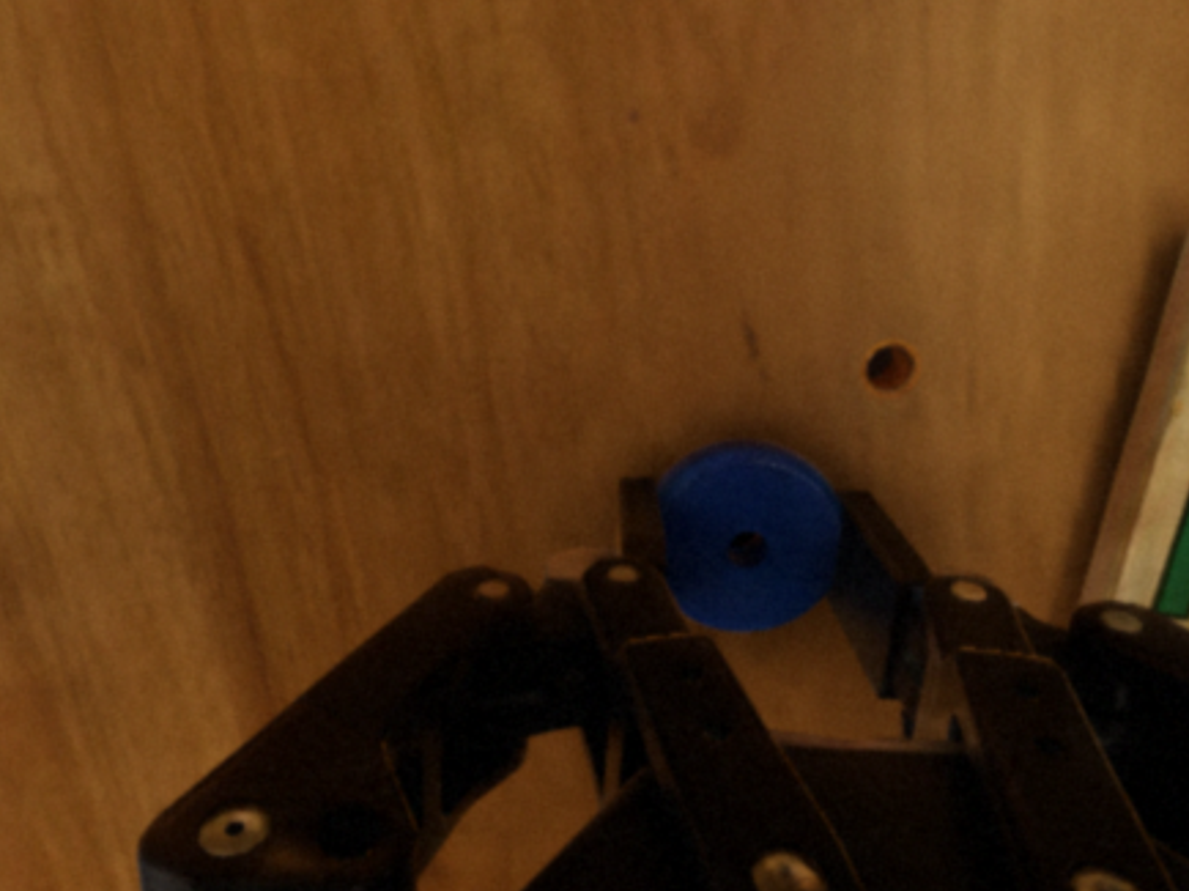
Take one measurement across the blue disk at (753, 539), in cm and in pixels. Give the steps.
Physical size ≈ 3.8 cm
Edge pixels: (742, 438), (763, 630)
Size in pixels = sqrt((763 - 742)^2 + (630 - 438)^2) = 193 px
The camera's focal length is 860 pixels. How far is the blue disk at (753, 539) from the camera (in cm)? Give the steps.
Distance from the camera = focal length * physical size / size in pixels = 860 * 3.8 / 193 = 16.9 cm
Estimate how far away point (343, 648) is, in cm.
18.1
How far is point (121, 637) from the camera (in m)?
0.18
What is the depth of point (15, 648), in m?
0.18
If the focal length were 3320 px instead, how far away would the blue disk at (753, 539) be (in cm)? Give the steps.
Distance from the camera = focal length * physical size / size in pixels = 3320 * 3.8 / 193 = 65.4 cm
